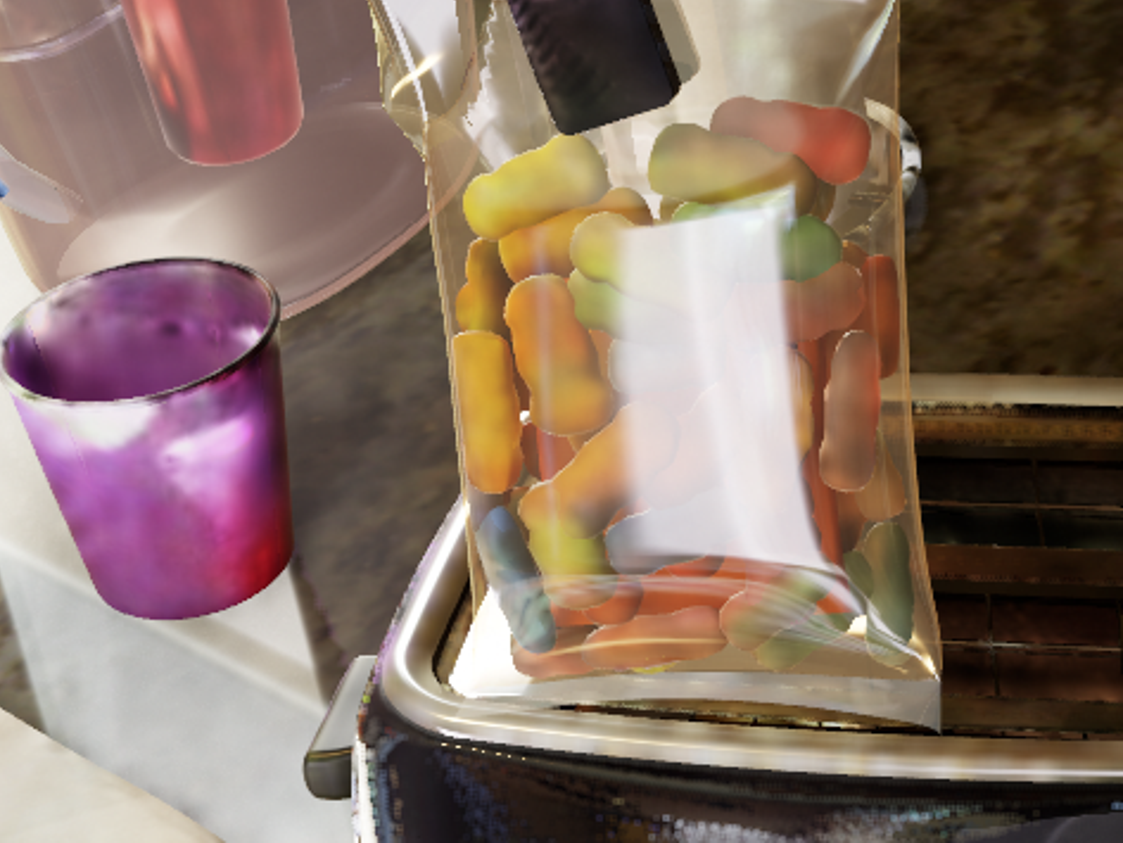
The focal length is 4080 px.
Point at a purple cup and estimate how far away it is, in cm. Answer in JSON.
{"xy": [176, 412], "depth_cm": 113.5}
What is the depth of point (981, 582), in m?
0.82
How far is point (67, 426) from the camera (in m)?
1.14
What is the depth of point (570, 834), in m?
0.80
